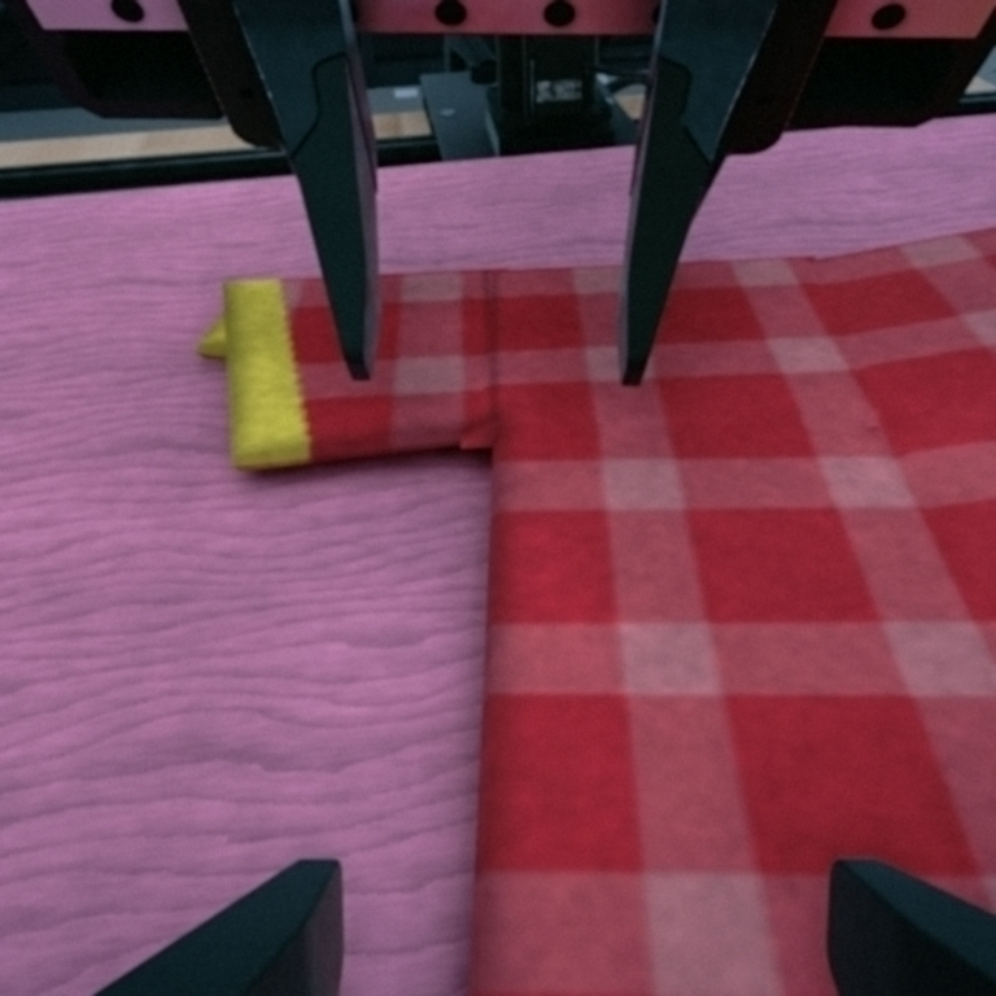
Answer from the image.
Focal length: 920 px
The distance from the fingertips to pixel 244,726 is 0.07 meters.
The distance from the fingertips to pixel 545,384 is 0.13 meters.
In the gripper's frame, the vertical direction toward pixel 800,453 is up.
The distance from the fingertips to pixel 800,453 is 0.11 meters.
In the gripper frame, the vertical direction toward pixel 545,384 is up.
